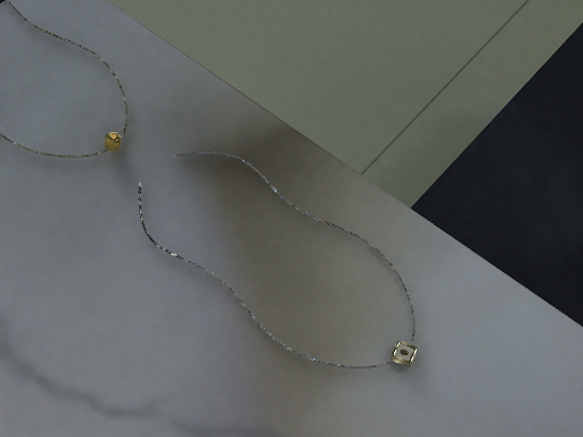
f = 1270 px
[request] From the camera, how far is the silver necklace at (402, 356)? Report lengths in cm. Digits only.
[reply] 57.8
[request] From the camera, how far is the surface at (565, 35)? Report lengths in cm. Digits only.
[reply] 161.5
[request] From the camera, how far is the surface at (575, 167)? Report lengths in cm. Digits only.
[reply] 121.7
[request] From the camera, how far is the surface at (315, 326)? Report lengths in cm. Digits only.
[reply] 59.2
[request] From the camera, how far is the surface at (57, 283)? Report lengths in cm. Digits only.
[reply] 60.7
